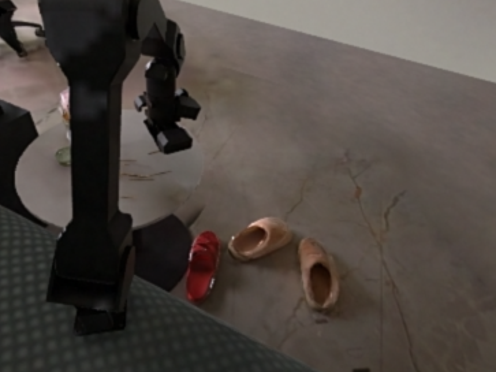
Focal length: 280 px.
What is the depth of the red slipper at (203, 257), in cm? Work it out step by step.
Actual size ≈ 24.0 cm
Opposite edges: (195, 302), (209, 231)
Size in the image = sqrt((209 - 195)^2 + (302 - 231)^2) = 72 px
Depth = focal length * actual size / size in the image = 280 * 24.0 / 72 = 93.3 cm
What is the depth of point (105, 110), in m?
0.260
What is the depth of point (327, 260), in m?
0.917
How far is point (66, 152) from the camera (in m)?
0.618
